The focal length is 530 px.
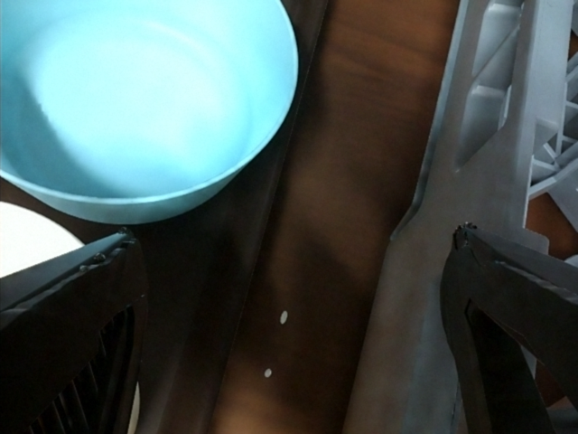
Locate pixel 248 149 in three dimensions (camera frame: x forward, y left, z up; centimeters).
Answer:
(20.0, 1.5, 2.6)

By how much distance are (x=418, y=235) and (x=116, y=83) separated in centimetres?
13.7

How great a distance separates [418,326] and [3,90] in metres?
0.17

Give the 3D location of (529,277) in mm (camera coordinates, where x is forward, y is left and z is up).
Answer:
(59, -27, -7)

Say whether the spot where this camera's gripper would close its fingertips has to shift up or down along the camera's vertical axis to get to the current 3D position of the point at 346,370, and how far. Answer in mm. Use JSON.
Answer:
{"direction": "down", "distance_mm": 48}

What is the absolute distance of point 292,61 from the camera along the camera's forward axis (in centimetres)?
18.6

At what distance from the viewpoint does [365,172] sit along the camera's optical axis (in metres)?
0.23

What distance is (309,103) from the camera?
0.790 ft

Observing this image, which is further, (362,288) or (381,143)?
(381,143)

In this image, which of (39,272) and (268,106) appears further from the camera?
(268,106)

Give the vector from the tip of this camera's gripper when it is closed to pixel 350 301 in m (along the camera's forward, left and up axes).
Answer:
(0.115, -0.024, -0.024)

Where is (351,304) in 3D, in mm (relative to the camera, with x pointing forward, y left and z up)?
(206, -25, -34)

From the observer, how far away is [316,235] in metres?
0.22

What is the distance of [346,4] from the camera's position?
268 mm

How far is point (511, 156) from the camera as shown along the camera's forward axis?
122mm

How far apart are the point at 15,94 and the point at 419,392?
0.598 ft

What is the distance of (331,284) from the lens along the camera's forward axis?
0.684 ft

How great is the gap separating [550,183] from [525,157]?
113 millimetres

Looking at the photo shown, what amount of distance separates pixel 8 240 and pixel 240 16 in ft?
0.43

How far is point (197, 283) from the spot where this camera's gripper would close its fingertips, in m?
0.11

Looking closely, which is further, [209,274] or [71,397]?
[209,274]

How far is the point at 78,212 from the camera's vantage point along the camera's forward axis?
0.569 ft

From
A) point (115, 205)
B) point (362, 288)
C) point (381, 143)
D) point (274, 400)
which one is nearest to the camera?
point (115, 205)

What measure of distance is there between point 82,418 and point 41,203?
0.502ft

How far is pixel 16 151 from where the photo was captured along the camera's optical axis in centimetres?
19.7

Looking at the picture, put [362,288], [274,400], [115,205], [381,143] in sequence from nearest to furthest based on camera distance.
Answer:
[115,205], [274,400], [362,288], [381,143]

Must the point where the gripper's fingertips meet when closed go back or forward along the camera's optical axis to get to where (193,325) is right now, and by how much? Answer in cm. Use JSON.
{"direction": "forward", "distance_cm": 9.9}
